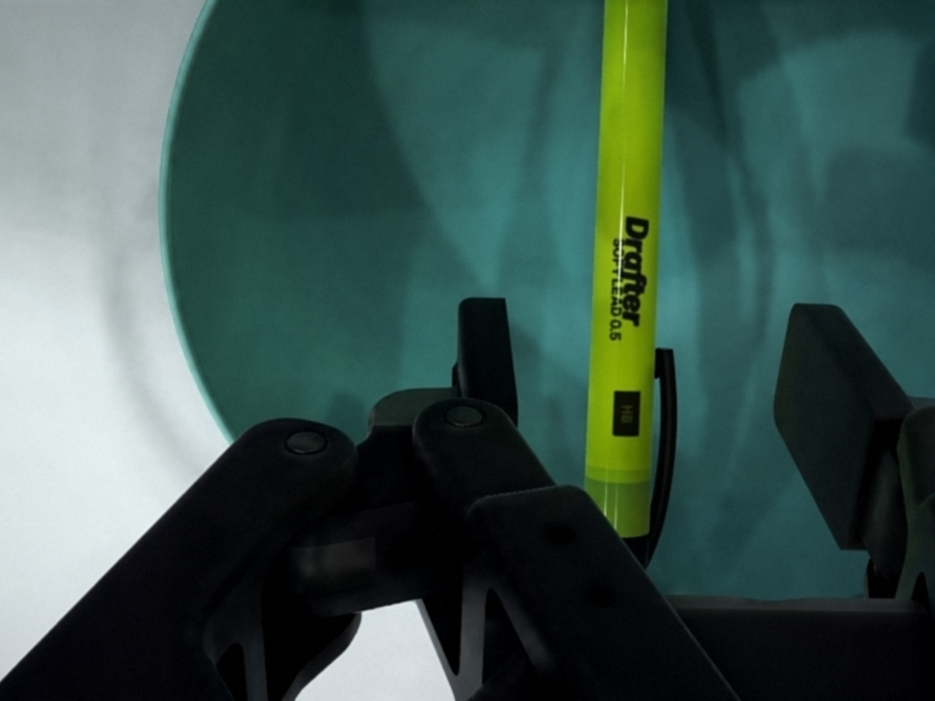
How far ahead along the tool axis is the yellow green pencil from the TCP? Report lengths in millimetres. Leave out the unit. 29
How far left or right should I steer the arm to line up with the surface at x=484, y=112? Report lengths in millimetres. 23 to the left
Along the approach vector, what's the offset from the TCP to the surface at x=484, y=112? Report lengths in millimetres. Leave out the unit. 74
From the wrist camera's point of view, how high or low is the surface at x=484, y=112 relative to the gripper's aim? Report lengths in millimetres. 21 up
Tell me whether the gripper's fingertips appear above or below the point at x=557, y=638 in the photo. above
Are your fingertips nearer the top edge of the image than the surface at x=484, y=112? no
